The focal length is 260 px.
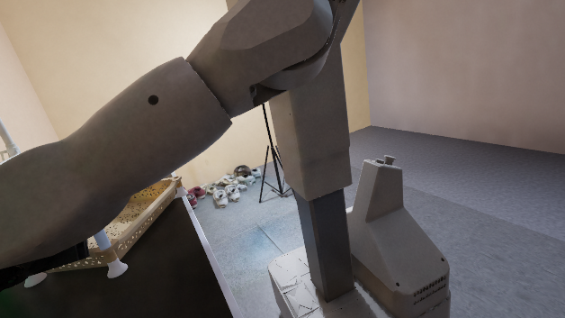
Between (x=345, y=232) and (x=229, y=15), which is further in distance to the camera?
(x=345, y=232)

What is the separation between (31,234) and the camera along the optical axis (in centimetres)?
24.5

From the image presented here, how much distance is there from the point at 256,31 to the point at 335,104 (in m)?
0.443

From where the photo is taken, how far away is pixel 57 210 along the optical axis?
0.250 meters

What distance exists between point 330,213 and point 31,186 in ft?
2.265

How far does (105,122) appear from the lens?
258mm

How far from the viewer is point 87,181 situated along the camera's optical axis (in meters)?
0.259

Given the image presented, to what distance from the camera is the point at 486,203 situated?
5.330 feet

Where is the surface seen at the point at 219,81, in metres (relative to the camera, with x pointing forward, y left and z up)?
(0.274, 0.066, 0.081)

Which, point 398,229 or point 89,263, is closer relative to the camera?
point 89,263

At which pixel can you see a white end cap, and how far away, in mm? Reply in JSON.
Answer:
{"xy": [117, 268], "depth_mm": 477}

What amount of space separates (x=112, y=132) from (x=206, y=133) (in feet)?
0.288

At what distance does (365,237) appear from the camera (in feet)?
2.936

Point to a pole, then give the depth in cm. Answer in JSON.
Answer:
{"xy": [103, 236], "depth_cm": 45.7}

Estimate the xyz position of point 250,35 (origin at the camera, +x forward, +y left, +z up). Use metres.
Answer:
(0.262, 0.032, 0.123)

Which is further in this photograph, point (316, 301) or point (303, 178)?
point (316, 301)

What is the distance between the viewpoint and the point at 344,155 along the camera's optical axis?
2.430 feet

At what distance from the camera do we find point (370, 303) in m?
0.869

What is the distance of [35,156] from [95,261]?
1.061ft
